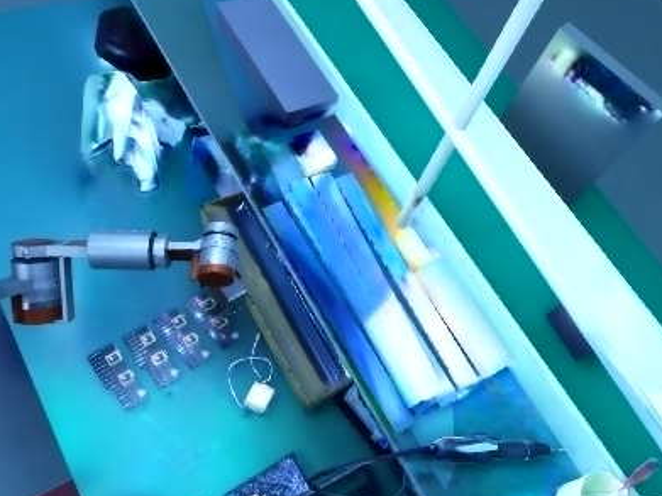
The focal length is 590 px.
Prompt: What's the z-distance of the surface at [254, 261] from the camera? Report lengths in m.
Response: 1.50

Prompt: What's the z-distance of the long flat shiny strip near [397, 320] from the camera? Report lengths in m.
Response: 1.18

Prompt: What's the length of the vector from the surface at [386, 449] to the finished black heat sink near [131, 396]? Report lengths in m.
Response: 0.58

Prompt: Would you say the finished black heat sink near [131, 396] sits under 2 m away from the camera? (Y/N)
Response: Y

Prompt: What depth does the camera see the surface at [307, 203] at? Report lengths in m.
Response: 1.27

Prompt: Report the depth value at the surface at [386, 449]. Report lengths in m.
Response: 1.32

